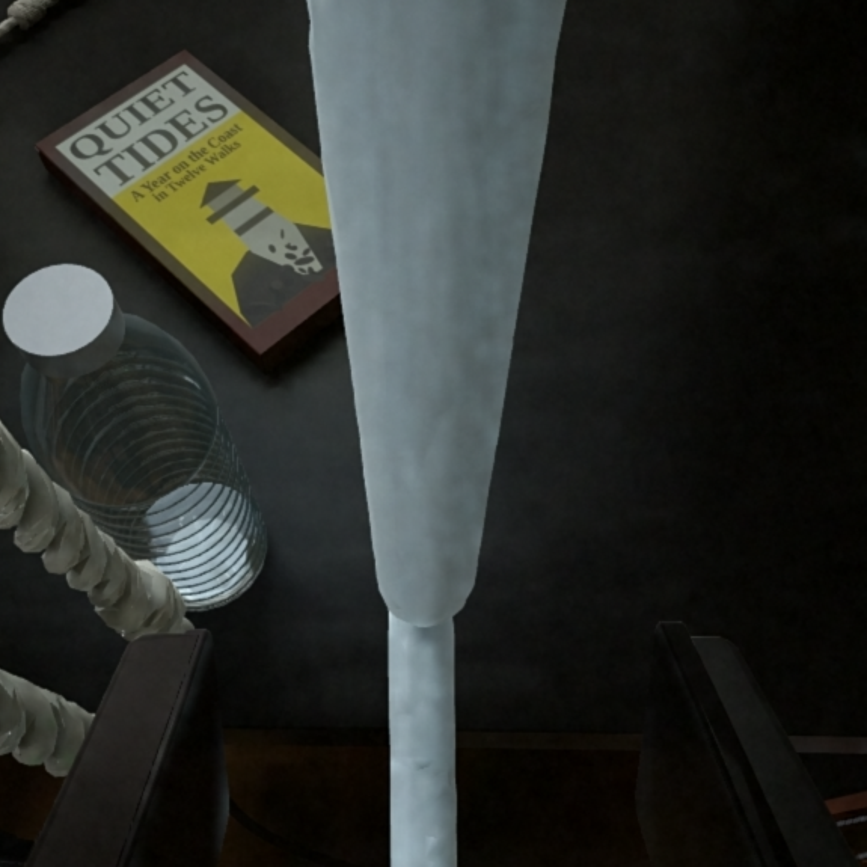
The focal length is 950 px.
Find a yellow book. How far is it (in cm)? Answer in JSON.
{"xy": [214, 180], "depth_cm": 51.0}
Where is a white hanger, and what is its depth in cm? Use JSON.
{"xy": [465, 61], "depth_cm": 2.3}
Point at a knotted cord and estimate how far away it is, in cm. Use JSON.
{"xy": [17, 11], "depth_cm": 57.4}
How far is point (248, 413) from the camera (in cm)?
47.2
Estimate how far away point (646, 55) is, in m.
0.577
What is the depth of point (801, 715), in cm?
40.7
